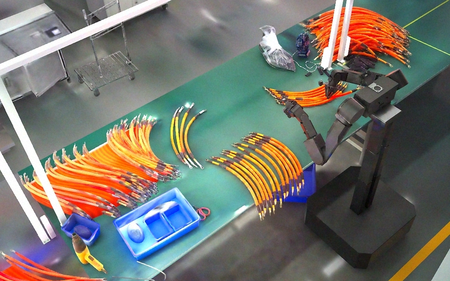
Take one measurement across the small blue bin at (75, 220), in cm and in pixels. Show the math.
Real span ≈ 20.8 cm
Edges: (65, 221), (98, 236)
Apparent span = √((98 − 65)² + (236 − 221)²) = 36 px
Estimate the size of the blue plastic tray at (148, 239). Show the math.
Real span ≈ 43.1 cm
Edges: (124, 241), (189, 203)
Apparent span = √((189 − 124)² + (241 − 203)²) = 75 px
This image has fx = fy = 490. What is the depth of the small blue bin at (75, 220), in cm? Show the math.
Distance = focal length × real span ÷ apparent span = 490 × 20.8 ÷ 36 = 283.1 cm
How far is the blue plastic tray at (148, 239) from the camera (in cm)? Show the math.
Distance = focal length × real span ÷ apparent span = 490 × 43.1 ÷ 75 = 281.6 cm
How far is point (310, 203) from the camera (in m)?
3.578
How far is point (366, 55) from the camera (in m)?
3.940
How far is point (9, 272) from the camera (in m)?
2.698
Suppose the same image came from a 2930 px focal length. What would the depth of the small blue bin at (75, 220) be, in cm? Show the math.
Distance = focal length × real span ÷ apparent span = 2930 × 20.8 ÷ 36 = 1692.9 cm
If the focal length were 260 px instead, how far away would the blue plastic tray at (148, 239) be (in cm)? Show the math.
Distance = focal length × real span ÷ apparent span = 260 × 43.1 ÷ 75 = 149.4 cm
